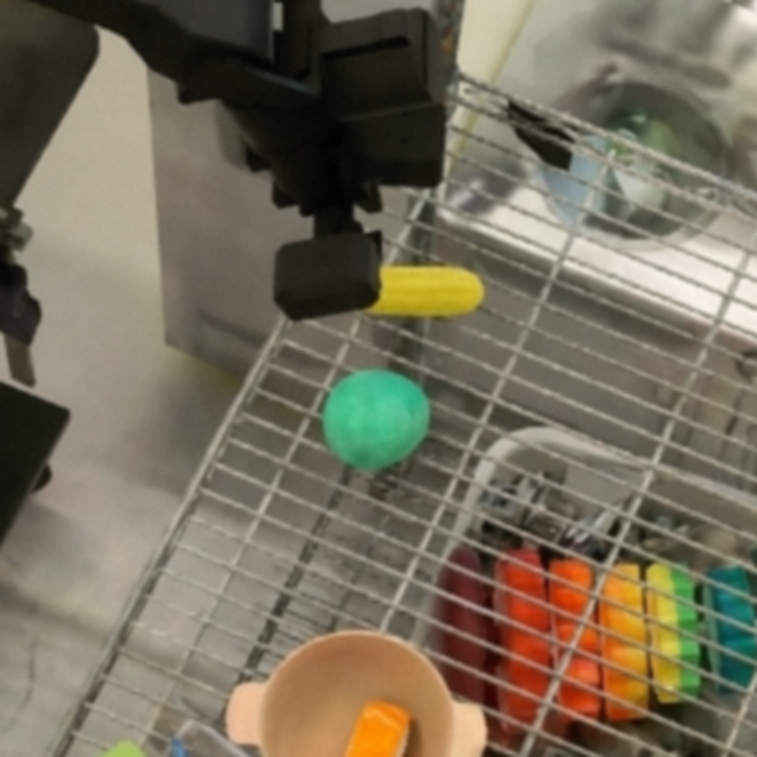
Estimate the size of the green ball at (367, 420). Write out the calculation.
Real size ≈ 6.7 cm
Edges: (323, 420), (428, 420)
Apparent size = 428 - 323 = 105 px
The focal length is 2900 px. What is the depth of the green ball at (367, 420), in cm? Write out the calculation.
Depth = focal length · real size / apparent size = 2900 · 6.7 / 105 = 185.0 cm
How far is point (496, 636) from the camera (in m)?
2.288
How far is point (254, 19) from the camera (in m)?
1.629
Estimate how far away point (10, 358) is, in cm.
204.8
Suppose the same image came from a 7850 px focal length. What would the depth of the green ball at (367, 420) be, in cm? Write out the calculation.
Depth = focal length · real size / apparent size = 7850 · 6.7 / 105 = 500.9 cm
